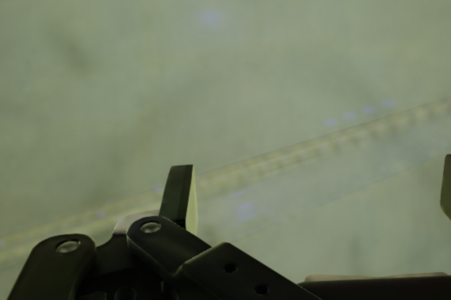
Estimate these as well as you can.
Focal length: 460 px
Prompt: In the direction the gripper is pointing, how far off is the point at x=9, y=125?
Response: Projected onto the approach axis, the distance from the fingertips to the point at x=9, y=125 comes to 32 millimeters.

Prompt: Does the end effector have to travel left to line up with the point at x=17, y=122? (yes/no)
Response: Yes.

Prompt: Can you see if the point at x=199, y=77 is left of the fingertips? (yes/no)
Response: Yes.

Prompt: I'd like the distance from the camera to the point at x=17, y=122.
Response: The point at x=17, y=122 is at a depth of 197 millimeters.

Prompt: Is the point at x=9, y=125 leftwards compared to the claw? (yes/no)
Response: Yes.

